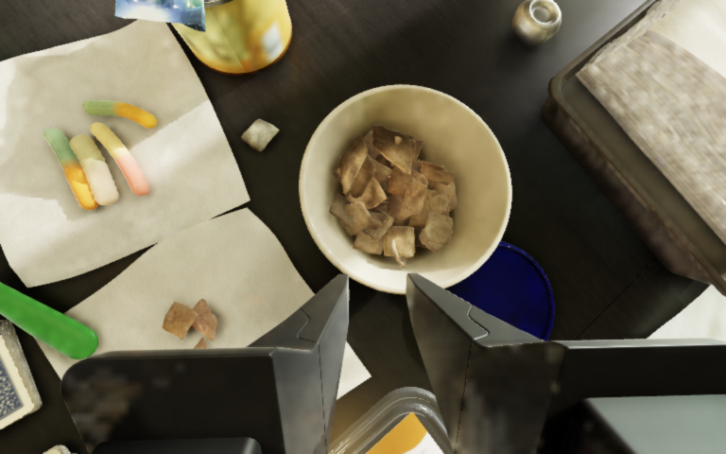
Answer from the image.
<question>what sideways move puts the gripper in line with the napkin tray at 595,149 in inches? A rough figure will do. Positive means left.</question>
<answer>-6</answer>
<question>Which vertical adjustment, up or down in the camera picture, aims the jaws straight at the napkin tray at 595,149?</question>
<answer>up</answer>
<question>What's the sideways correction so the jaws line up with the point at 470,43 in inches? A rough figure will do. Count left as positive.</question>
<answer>-4</answer>
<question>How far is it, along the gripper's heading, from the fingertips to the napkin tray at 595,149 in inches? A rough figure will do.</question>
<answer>4</answer>
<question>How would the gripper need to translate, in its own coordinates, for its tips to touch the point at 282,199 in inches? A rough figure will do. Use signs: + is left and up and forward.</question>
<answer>3, 1, 4</answer>
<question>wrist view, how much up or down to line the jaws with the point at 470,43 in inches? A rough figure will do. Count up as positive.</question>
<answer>5</answer>
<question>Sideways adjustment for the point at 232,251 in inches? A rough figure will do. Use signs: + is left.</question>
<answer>4</answer>
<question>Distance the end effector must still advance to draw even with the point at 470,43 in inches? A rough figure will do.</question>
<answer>6</answer>
